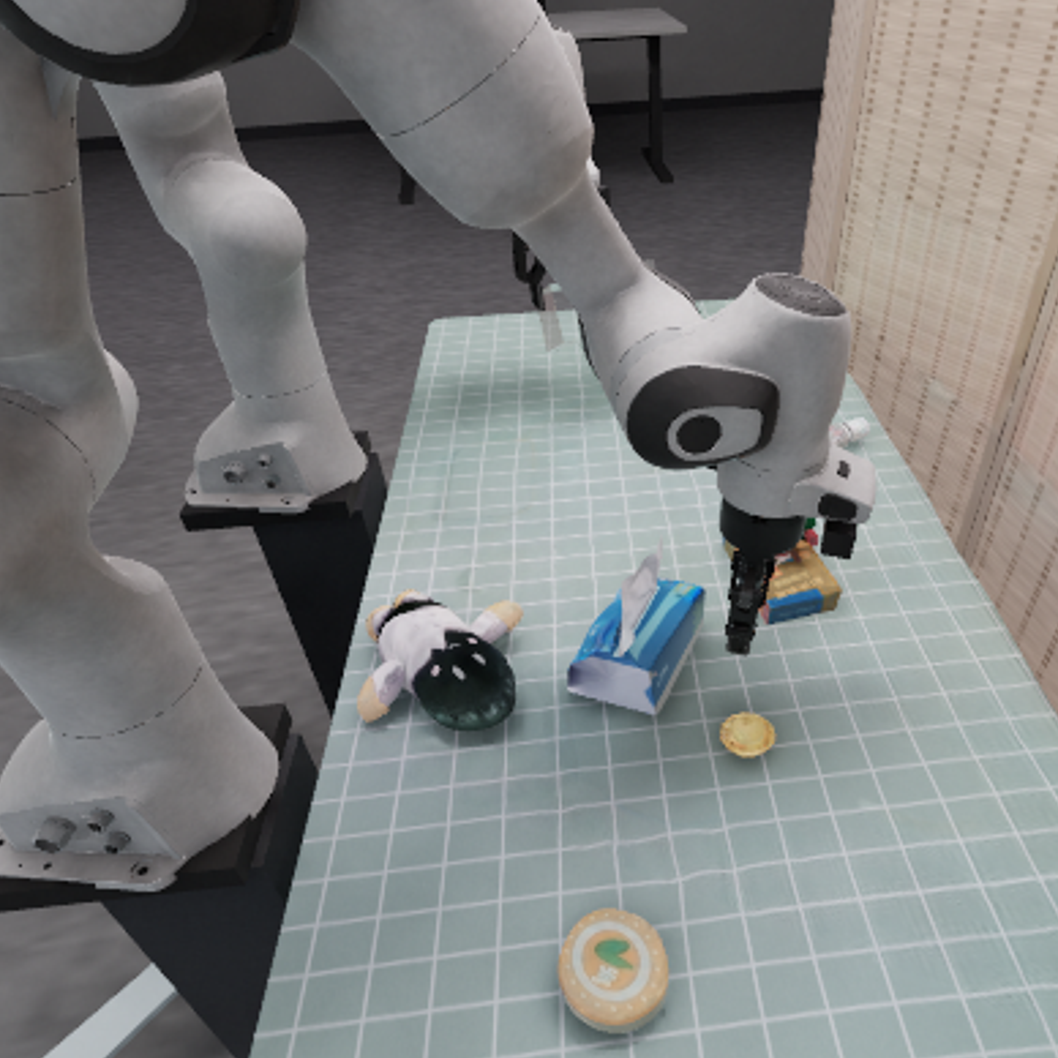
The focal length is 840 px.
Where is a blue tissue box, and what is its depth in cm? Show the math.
Pixel: (609, 683)
Edges: (608, 702), (670, 578)
Apparent size = √((670 - 608)² + (702 - 578)²) = 139 px
True size ≈ 14.1 cm
Depth = focal length · true size / apparent size = 840 · 14.1 / 139 = 85.2 cm
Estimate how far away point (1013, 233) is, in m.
1.243
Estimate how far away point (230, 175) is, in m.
0.832
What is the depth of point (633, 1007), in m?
0.578
